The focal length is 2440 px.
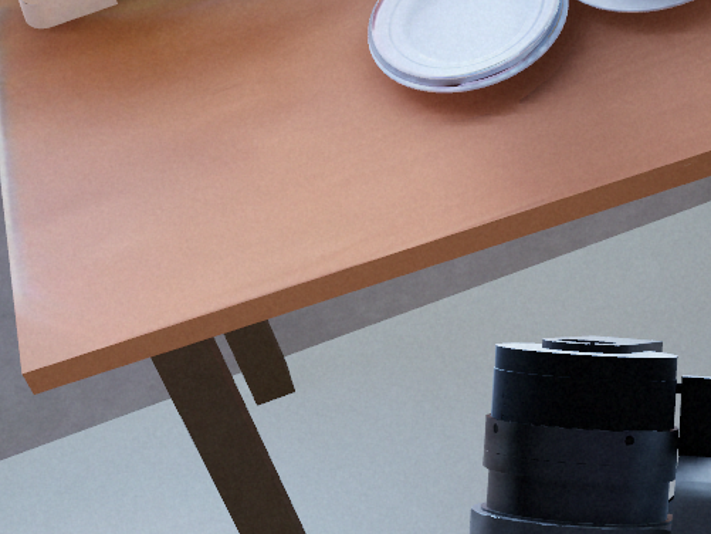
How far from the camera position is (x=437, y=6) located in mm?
1881

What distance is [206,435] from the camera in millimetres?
1927

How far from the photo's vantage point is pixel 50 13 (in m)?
2.002

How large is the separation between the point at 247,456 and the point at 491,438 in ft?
3.252

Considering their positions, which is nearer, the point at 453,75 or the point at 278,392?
the point at 453,75

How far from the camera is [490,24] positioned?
1.851 m

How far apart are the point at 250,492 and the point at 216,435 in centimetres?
8.1

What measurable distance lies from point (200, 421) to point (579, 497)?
0.981m

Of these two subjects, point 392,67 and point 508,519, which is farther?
point 392,67

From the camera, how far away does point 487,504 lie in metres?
0.989

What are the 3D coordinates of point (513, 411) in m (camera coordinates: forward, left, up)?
(0.969, -0.063, -0.057)

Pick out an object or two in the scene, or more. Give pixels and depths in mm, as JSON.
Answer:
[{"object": "white plate", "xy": [457, 0], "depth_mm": 1879}]

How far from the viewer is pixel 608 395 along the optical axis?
955 millimetres

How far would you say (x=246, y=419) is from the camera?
6.352 ft

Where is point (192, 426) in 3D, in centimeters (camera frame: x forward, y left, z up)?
(191.6, 12.9, -12.6)

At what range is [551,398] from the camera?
958 mm

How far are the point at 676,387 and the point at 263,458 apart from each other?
1.007 metres

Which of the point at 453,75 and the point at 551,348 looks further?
the point at 453,75
